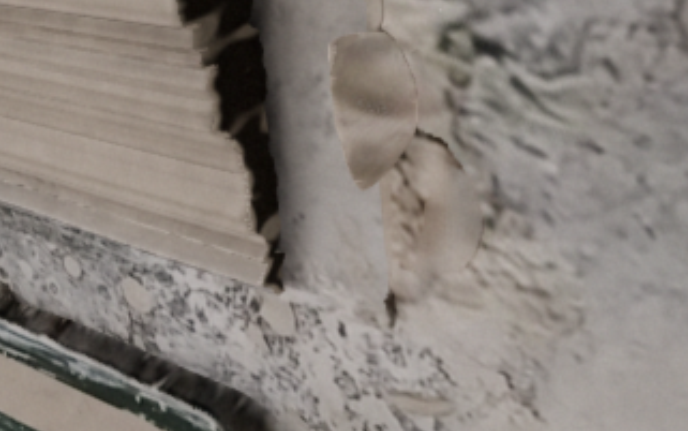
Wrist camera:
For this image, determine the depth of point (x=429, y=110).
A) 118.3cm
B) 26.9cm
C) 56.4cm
B) 26.9cm
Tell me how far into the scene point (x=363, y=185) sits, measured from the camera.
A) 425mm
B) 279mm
B) 279mm
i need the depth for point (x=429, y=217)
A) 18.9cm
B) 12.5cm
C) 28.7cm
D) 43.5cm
C) 28.7cm
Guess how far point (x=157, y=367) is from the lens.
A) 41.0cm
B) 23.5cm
A) 41.0cm
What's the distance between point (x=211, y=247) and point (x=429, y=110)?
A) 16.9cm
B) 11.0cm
B) 11.0cm
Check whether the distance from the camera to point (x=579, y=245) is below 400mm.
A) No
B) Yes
B) Yes
